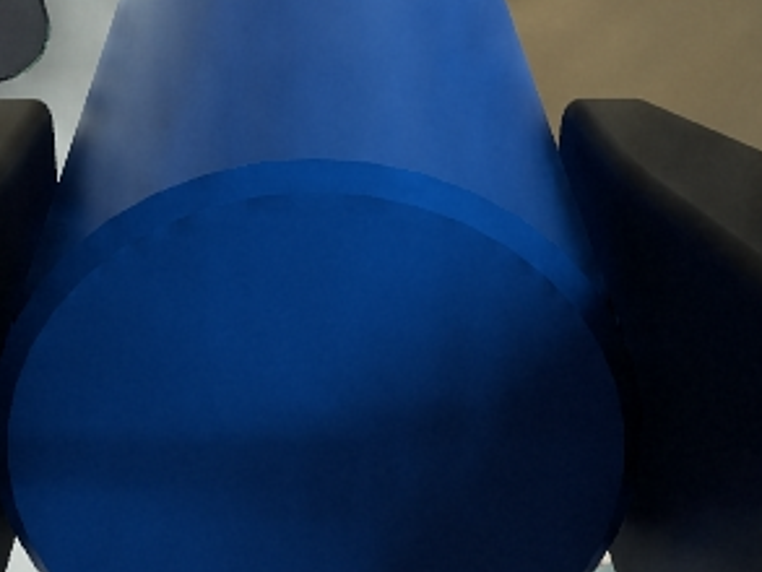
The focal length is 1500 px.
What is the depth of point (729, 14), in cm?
25.3
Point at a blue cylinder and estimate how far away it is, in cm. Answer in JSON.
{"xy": [274, 266], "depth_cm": 6.2}
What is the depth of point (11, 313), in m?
0.069
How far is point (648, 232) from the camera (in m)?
0.064
